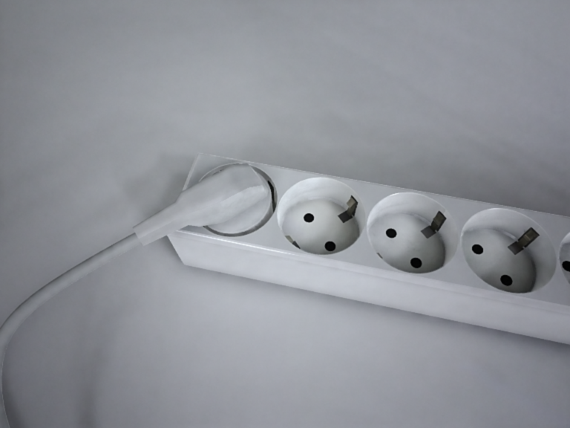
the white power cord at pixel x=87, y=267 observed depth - 17.6 cm.
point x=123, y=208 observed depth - 25.4 cm.
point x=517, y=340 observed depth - 21.4 cm.
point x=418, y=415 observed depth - 19.8 cm.
